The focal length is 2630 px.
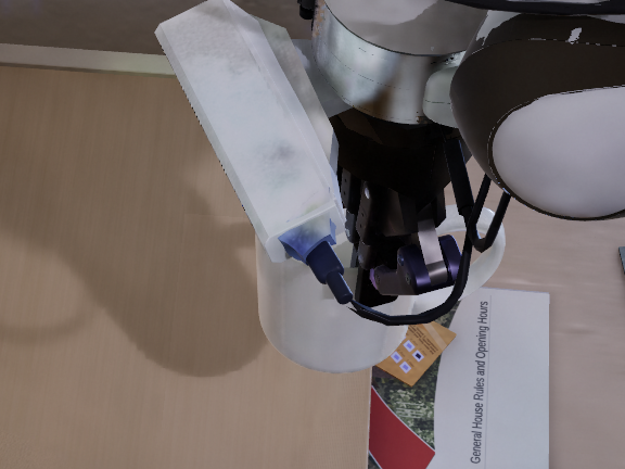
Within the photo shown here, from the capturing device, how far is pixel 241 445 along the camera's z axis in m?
1.53

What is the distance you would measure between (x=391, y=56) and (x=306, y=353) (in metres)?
0.28

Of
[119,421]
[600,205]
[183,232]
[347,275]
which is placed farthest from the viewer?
[183,232]

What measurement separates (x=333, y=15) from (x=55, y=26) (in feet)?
2.51

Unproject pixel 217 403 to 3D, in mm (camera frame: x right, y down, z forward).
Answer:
(-56, 100, 1551)

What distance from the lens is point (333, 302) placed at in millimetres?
1323

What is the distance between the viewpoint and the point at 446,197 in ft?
5.64

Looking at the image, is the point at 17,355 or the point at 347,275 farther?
the point at 17,355

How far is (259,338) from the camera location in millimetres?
1586

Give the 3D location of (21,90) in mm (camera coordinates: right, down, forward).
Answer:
(-190, -94, 1714)

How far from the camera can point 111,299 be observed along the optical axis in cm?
160.0

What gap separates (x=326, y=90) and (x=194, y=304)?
45.9cm

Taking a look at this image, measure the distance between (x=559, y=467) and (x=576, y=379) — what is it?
6.9 centimetres

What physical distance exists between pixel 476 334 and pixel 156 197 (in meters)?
0.22

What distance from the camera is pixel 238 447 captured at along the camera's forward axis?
1.53 meters

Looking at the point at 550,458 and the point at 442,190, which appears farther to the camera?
the point at 550,458

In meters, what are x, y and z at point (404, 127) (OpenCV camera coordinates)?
(0.041, -0.047, 1.168)

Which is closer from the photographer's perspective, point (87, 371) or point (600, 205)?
point (600, 205)

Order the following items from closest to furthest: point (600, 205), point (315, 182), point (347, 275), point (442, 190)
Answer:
point (600, 205) < point (315, 182) < point (442, 190) < point (347, 275)

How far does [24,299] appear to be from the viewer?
5.236ft

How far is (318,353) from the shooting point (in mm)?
1360

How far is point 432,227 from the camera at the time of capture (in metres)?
1.22

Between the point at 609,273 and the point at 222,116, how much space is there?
57.9 centimetres
